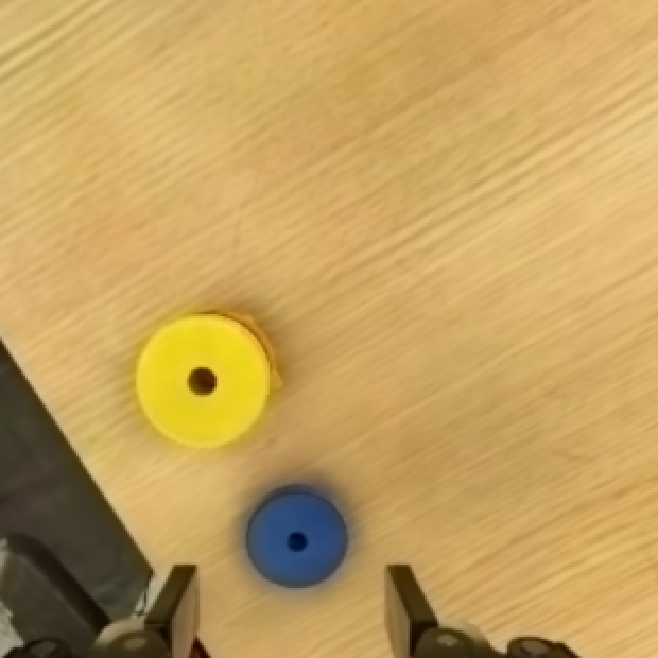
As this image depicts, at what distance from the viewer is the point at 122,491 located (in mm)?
201

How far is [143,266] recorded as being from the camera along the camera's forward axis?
0.200 meters

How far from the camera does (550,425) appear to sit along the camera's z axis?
0.694ft

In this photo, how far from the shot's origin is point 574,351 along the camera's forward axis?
0.212 m

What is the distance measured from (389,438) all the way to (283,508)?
0.046 metres

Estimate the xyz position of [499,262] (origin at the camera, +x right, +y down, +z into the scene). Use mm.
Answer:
(58, -20, 209)

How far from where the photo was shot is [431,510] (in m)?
0.209

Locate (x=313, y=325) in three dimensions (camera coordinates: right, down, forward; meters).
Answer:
(-0.007, 0.002, 0.205)

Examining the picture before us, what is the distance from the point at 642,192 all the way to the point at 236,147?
0.139 metres

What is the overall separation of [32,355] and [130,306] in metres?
0.040

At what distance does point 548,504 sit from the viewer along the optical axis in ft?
0.696

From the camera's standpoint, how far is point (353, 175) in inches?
8.07

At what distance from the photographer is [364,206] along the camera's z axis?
0.206 m

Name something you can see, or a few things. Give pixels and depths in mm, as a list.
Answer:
- yellow disc (172, 385): 149 mm
- blue disc (270, 521): 194 mm
